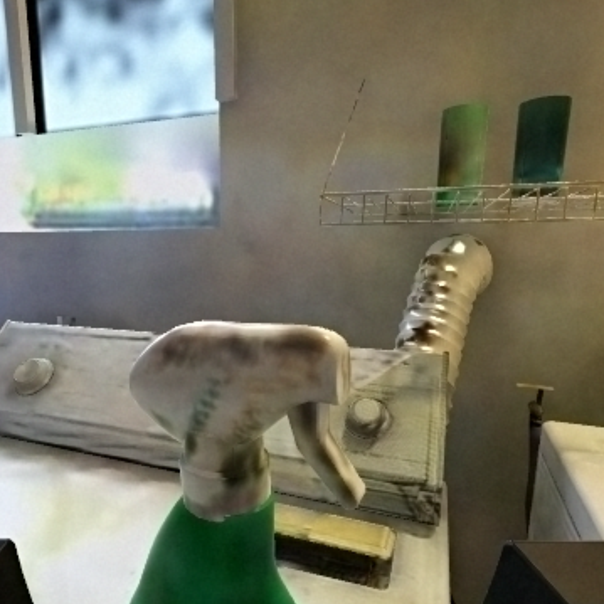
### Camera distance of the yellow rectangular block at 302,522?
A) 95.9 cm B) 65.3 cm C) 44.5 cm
C)

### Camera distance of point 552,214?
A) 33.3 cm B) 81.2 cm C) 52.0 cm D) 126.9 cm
B)

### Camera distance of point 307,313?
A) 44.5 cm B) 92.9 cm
B)

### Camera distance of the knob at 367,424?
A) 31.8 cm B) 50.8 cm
B)

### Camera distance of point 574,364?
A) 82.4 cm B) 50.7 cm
A)

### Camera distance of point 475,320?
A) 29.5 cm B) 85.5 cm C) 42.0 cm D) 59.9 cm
B)

